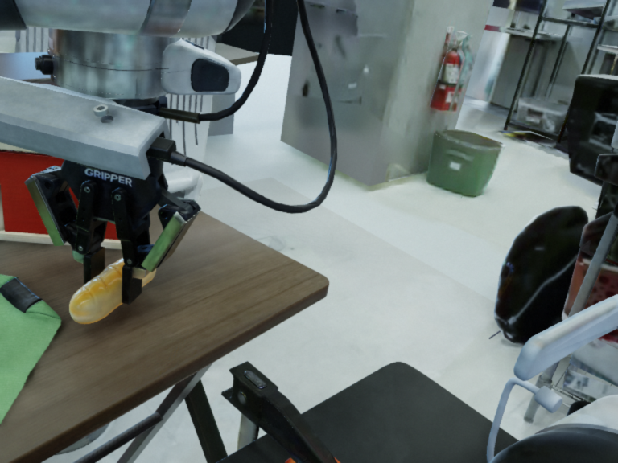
The spot at column 163, row 56 vs the headset @ column 587, row 439, which is nearer the lens? Reply in plain English.
Of the spot at column 163, row 56 and the headset @ column 587, row 439, the lower depth value goes to the headset @ column 587, row 439.
Next: the spot at column 175, row 206 or the spot at column 87, row 146, which is closer to the camera? Reply in plain English.
Looking at the spot at column 175, row 206 and the spot at column 87, row 146, the camera sits closer to the spot at column 87, row 146.
Order the spot at column 13, row 108 and the spot at column 374, row 358 by distance to the camera: which is closest? Reply in plain English.
Measured from the camera, the closer of the spot at column 13, row 108 and the spot at column 374, row 358 is the spot at column 13, row 108.
Which object, the spot at column 498, row 451 or the spot at column 55, row 112, has more distance to the camera? Reply in plain English.
Of the two, the spot at column 498, row 451 and the spot at column 55, row 112, the farther is the spot at column 498, row 451.
